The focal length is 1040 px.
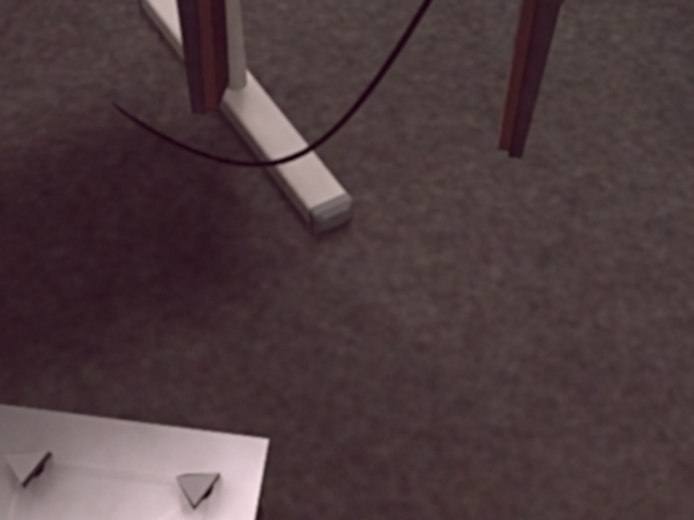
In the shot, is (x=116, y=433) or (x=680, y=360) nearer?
(x=116, y=433)

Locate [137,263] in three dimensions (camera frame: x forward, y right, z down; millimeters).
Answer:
(1177, -228, 5)

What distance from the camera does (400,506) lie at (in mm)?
992

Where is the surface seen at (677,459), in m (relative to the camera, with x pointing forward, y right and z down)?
(1.024, 0.335, 0.202)

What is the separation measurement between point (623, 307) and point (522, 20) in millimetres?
937

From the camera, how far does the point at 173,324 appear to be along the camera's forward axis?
3.693 feet

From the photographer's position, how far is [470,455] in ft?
3.37

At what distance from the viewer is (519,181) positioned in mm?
1262

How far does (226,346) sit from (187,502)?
1017 millimetres

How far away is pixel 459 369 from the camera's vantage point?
1091 millimetres

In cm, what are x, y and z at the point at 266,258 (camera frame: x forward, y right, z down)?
(118.3, -8.9, -0.1)

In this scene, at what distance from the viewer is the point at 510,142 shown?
27.5 centimetres

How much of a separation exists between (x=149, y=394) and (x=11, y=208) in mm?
301

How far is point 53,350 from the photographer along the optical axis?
1104 millimetres

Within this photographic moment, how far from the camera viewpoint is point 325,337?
1.12 metres

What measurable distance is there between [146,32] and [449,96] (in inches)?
15.80

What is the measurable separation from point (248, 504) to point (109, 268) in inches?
43.36

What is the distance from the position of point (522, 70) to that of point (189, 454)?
0.18 m

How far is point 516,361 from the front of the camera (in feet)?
3.60
